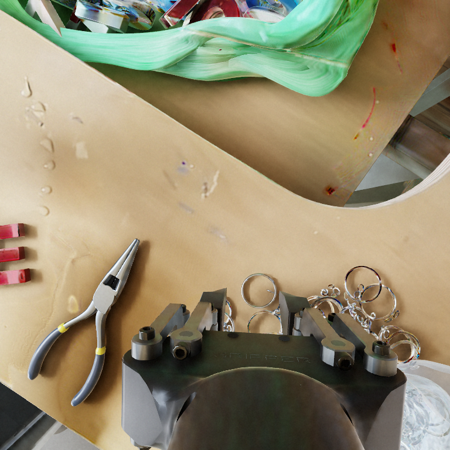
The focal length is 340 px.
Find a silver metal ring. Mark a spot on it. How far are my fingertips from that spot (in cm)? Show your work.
Where the fingertips would meet: at (251, 294), depth ≈ 23.0 cm
Silver metal ring: at (268, 304), depth ≈ 23.9 cm
Ahead = object depth − fingertip depth = 23.9 − 23.0 = 0.9 cm
Right of the fingertips ≈ 1.2 cm
Down from the fingertips ≈ 0.9 cm
Distance = √(ahead² + right² + down²) = √(0.9² + 1.2² + 0.9²) = 1.7 cm
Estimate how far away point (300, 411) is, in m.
0.071
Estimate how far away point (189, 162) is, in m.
0.241
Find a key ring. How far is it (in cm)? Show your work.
Location: (358, 300)
Edge pixels: (344, 284), (381, 284)
Apparent size = 381 − 344 = 37 px
True size ≈ 2.5 cm
Depth = focal length × true size / apparent size = 340 × 2.5 / 37 = 23.0 cm
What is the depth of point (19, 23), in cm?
24.6
